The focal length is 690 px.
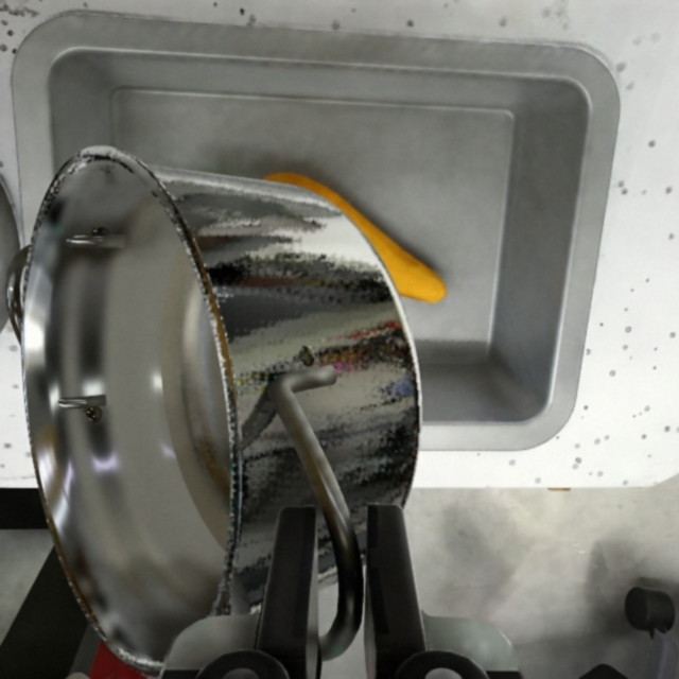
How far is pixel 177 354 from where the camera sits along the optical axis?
25.2 cm

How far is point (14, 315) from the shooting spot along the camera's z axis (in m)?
0.236

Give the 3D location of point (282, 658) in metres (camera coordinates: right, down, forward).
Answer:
(-0.007, 0.041, 0.089)

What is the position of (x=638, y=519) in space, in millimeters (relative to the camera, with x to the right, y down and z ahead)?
(446, 268, 1037)

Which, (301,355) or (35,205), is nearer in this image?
(301,355)

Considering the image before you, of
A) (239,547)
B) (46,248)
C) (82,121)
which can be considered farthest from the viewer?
(82,121)

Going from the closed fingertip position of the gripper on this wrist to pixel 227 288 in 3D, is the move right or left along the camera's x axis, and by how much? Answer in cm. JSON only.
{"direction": "left", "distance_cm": 2.2}

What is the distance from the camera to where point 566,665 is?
1102mm

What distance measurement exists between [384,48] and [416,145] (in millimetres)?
84

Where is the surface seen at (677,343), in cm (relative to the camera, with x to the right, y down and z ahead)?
(16.4, 0.2, 33.7)

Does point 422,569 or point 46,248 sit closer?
point 46,248

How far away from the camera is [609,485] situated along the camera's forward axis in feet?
1.169

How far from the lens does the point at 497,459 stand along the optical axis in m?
0.346

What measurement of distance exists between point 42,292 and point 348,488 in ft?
0.402

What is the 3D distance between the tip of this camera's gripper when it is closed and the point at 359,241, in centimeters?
7.7

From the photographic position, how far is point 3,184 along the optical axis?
288 mm

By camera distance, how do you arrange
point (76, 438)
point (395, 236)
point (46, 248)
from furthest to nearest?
point (395, 236)
point (76, 438)
point (46, 248)

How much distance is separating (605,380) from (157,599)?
23.6 centimetres

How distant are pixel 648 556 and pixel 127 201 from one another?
1075mm

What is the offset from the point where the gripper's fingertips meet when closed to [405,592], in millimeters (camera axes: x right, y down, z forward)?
(9, -3, -28)

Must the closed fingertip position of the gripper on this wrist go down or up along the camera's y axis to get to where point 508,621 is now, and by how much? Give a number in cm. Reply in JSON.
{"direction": "down", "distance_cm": 39.3}

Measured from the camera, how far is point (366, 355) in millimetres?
154

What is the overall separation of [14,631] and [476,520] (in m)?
0.622

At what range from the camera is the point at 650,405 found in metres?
0.346

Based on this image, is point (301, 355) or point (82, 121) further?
point (82, 121)

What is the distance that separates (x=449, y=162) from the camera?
1.205ft

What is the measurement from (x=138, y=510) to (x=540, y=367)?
20.7 cm
